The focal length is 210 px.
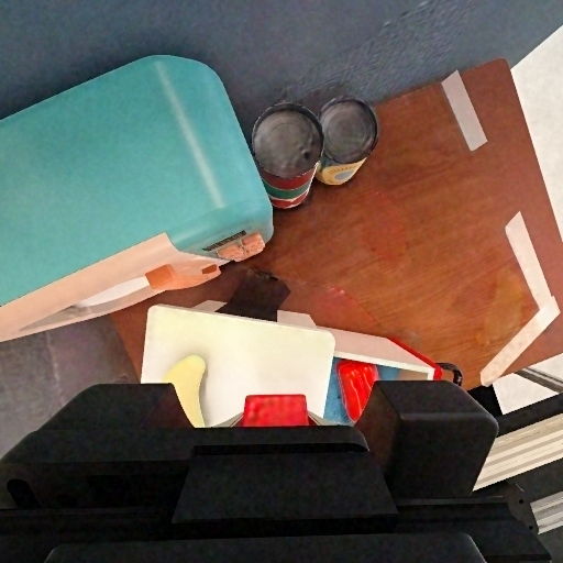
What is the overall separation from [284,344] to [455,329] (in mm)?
254

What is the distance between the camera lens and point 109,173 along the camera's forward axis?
11.4 cm

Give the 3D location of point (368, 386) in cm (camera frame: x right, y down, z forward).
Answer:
(8.3, 10.0, 19.7)

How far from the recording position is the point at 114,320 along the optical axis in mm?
268

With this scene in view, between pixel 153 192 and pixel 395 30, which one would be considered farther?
pixel 395 30

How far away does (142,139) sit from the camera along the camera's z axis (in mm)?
114

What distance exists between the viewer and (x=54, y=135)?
0.367 ft

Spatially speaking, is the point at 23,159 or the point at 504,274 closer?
the point at 23,159

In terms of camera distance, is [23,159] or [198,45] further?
[198,45]

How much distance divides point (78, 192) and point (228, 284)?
0.17 metres

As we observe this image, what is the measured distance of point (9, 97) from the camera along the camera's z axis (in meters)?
0.12

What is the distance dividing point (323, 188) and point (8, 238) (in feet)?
0.89

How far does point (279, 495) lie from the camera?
0.03 metres

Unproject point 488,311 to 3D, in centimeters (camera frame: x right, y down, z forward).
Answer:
(27.7, 4.0, 27.6)

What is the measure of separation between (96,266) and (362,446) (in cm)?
14.8

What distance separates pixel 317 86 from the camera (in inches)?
7.97

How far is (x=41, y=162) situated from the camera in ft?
0.37
